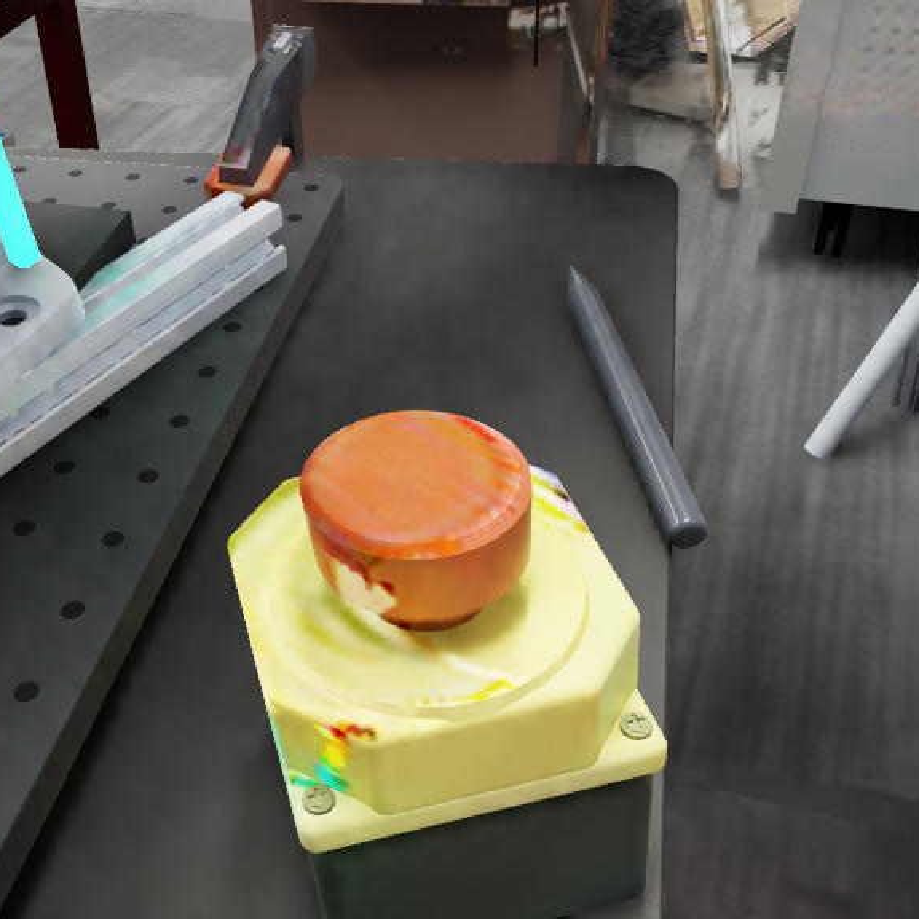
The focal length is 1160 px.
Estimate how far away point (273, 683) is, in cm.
20.2
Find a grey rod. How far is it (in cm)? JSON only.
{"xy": [645, 452], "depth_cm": 33.3}
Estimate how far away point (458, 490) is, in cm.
19.4
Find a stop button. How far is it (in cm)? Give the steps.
Pixel: (445, 757)
Edges: (268, 716), (639, 623)
Apparent span = sqrt((639 - 268)^2 + (716 - 623)^2) = 382 px
Real span ≈ 6.8 cm
Depth = focal length * real span / apparent span = 1160 * 6.8 / 382 = 20.6 cm
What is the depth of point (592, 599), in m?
0.21
